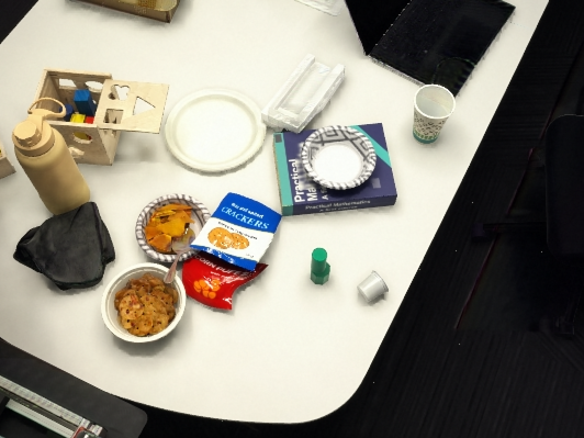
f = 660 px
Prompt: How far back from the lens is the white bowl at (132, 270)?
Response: 125 cm.

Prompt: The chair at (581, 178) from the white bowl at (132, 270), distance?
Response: 124 cm.

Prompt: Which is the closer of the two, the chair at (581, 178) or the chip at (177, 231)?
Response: The chip.

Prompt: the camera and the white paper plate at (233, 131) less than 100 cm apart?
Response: No.

